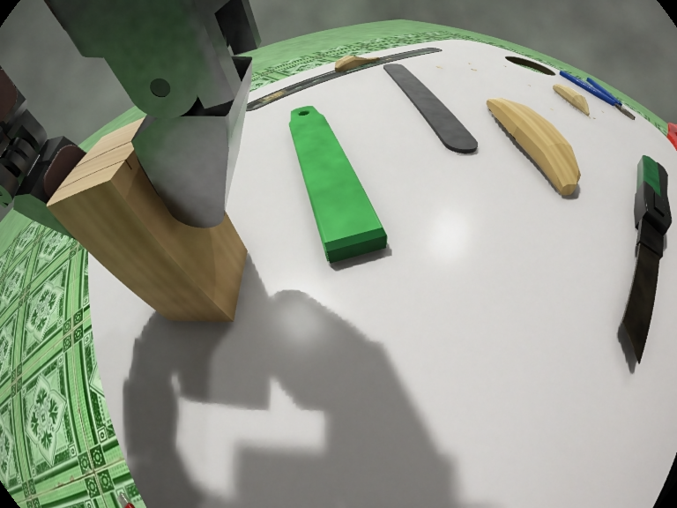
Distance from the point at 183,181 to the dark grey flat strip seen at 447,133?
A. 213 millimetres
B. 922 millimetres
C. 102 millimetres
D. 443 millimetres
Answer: A
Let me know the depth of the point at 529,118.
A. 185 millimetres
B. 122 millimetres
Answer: A
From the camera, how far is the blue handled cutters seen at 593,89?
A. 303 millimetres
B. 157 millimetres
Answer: A
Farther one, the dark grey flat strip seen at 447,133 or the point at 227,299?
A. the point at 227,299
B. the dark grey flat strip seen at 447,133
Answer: B
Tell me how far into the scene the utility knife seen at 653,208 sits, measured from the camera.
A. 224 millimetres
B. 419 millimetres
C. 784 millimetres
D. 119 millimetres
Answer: D
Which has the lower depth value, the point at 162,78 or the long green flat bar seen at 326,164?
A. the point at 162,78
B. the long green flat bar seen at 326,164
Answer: A
